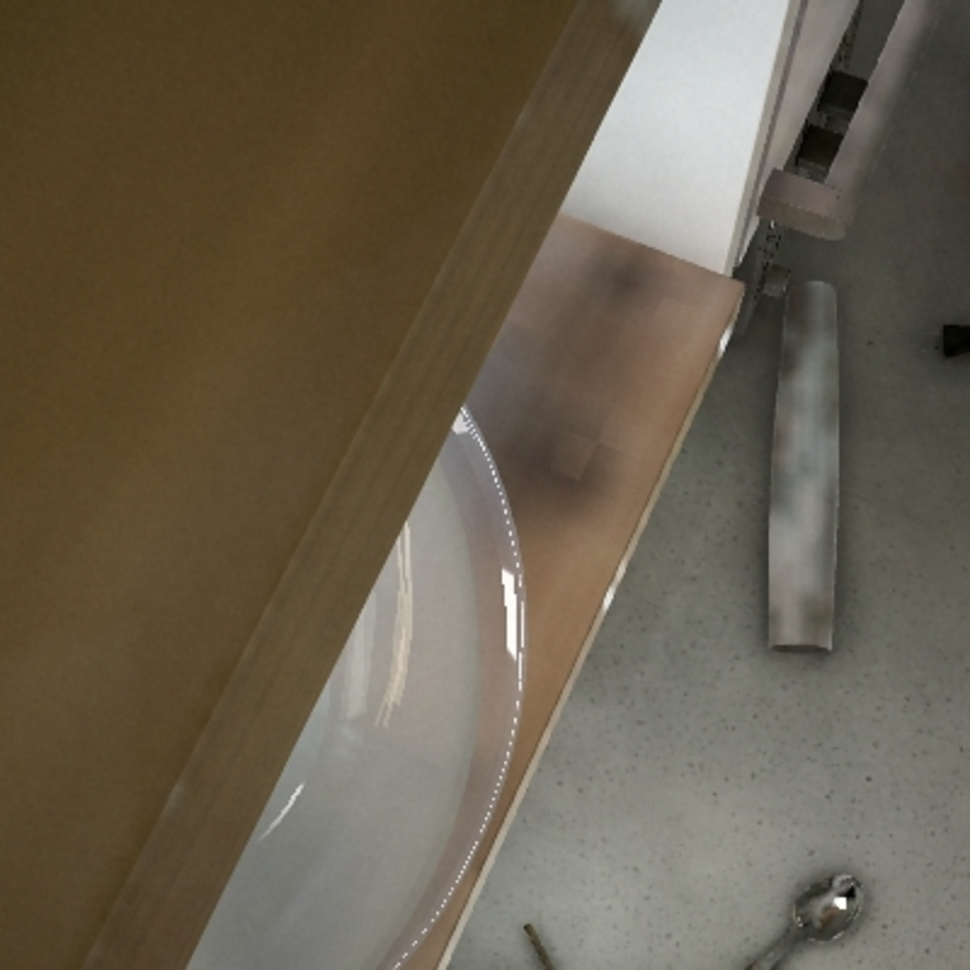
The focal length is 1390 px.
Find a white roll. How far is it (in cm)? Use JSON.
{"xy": [796, 549], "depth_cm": 98.8}
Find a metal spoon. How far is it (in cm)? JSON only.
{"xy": [816, 910], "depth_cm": 93.8}
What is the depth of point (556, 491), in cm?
49.7
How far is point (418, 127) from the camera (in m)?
0.142
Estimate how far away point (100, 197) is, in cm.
14.2
